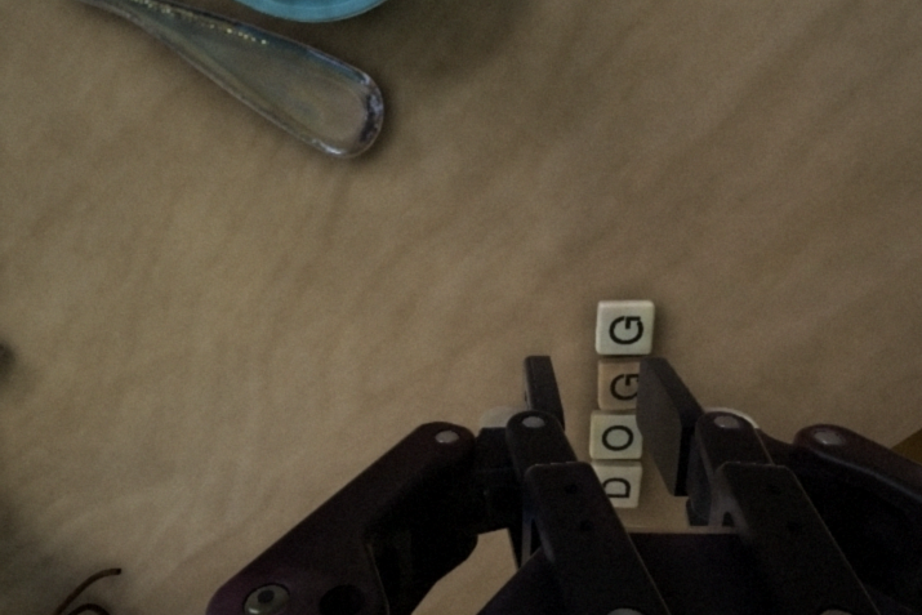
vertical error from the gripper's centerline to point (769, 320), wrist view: up: 0.008m
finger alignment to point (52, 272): left: 0.180m; up: 0.024m
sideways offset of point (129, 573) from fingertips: left: 0.182m
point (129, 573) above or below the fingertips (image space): below
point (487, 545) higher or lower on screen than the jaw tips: lower
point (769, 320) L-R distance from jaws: right: 0.066m
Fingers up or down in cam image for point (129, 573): down
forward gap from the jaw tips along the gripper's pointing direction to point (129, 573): 0.043m
